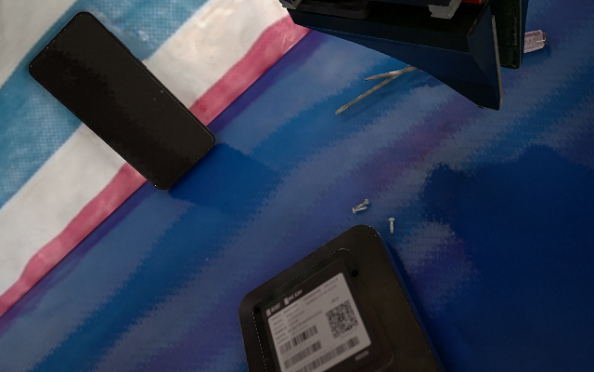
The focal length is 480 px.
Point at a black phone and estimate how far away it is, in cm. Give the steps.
Pixel: (104, 70)
Endpoints: (94, 132), (151, 72)
Size in the image = √((151 − 94)² + (132 − 72)²) = 83 px
Physical size ≈ 8.0 cm
Depth = focal length × physical size ÷ size in the image = 480 × 8.0 ÷ 83 = 46.3 cm
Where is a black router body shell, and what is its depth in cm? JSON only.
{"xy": [427, 339], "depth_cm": 25.5}
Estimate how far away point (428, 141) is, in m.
0.335
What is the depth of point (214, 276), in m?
0.389
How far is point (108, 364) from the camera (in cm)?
41.1
